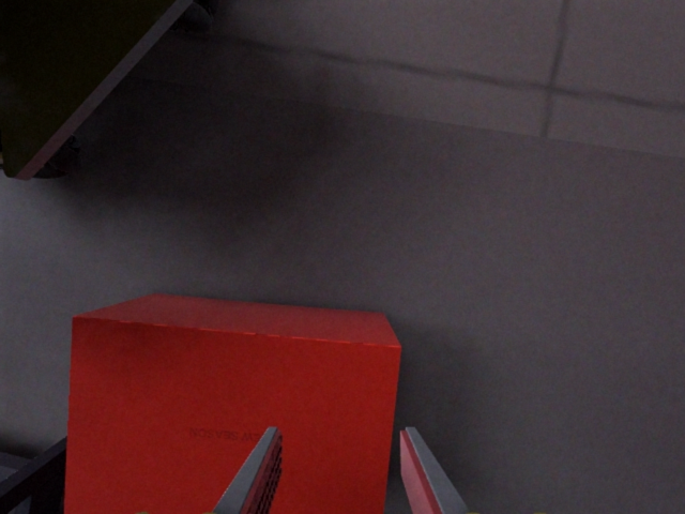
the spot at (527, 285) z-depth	36.8 cm
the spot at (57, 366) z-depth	37.4 cm
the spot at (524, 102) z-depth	35.5 cm
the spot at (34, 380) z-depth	37.6 cm
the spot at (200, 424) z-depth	26.1 cm
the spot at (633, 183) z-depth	36.1 cm
